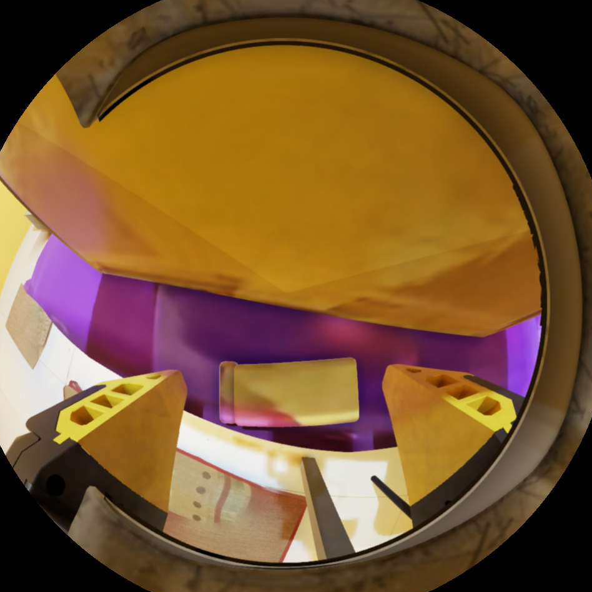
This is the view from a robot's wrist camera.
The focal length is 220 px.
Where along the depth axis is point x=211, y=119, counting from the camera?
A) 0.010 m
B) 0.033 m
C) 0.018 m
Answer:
B
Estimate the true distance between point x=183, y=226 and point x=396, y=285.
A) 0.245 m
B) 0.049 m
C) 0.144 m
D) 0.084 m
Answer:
D
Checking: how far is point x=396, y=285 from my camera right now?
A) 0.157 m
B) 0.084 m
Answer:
B
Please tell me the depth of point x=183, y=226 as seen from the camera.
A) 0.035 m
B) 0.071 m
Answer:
B
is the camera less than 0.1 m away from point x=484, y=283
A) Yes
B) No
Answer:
A
